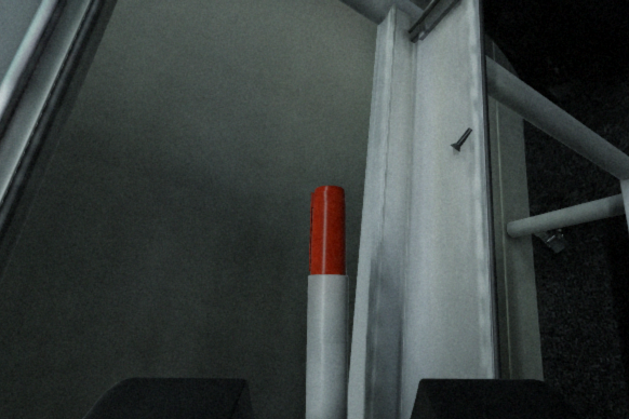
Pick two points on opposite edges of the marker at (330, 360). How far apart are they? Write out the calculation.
Actual size: about 1.8 cm
Opposite edges: (307, 360), (347, 360)
Apparent size = 347 - 307 = 40 px
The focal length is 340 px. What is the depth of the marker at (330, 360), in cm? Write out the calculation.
Distance from the camera = focal length * actual size / apparent size = 340 * 1.8 / 40 = 15.3 cm
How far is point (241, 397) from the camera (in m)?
0.046
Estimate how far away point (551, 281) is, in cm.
78.5
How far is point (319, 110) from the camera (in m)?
0.623
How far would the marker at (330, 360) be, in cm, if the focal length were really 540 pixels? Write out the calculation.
Distance from the camera = focal length * actual size / apparent size = 540 * 1.8 / 40 = 24.3 cm
